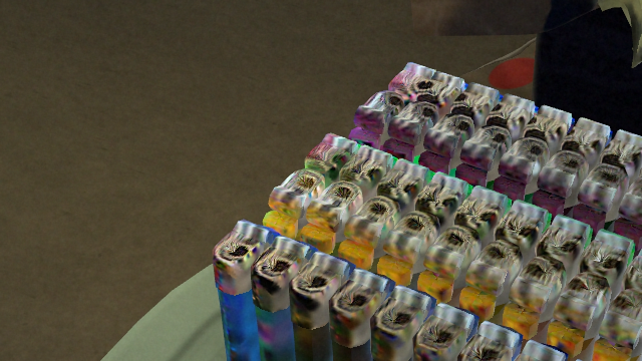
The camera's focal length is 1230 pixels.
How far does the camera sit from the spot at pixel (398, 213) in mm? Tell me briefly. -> Its depth is about 356 millimetres.
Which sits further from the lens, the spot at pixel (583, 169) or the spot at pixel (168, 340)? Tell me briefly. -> Farther: the spot at pixel (168, 340)
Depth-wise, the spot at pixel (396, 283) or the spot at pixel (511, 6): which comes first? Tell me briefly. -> The spot at pixel (396, 283), it seems.
